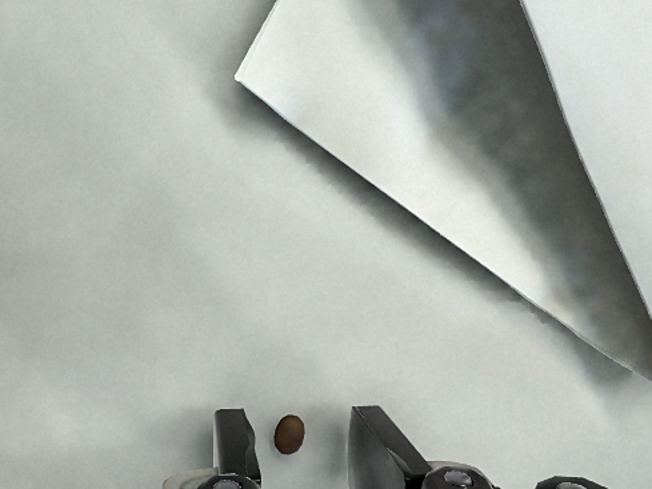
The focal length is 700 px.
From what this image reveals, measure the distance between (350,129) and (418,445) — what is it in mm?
84

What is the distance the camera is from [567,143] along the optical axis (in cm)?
17.2

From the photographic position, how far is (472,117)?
166mm

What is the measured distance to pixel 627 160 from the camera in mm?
151

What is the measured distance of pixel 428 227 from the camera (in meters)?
0.17

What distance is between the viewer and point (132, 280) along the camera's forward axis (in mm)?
160

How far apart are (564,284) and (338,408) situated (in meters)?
0.06

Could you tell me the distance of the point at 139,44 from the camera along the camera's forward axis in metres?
0.15

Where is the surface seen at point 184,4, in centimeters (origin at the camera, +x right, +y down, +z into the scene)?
(-3.1, -5.1, 15.3)

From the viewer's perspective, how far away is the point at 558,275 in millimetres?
177

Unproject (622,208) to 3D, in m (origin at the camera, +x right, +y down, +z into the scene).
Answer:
(0.059, -0.006, 0.155)

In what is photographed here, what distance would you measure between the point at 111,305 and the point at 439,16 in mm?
96

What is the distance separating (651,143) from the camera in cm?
15.1

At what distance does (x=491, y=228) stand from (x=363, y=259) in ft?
0.10

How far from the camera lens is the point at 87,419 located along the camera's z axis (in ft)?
0.53

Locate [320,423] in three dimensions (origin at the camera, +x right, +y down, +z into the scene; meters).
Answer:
(-0.002, 0.046, 0.176)
